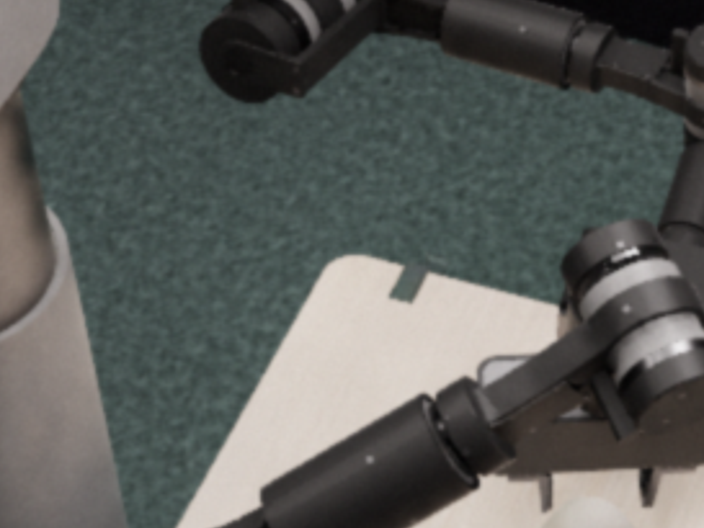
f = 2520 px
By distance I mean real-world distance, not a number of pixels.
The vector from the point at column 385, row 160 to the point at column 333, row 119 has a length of 0.10 m.
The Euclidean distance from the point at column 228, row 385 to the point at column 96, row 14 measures 0.67 m.
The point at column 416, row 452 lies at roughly 1.31 m from the camera.
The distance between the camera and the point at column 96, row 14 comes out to 3.30 m.
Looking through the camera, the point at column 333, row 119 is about 3.14 m away.
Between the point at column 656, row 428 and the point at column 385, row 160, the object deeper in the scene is the point at column 385, row 160.
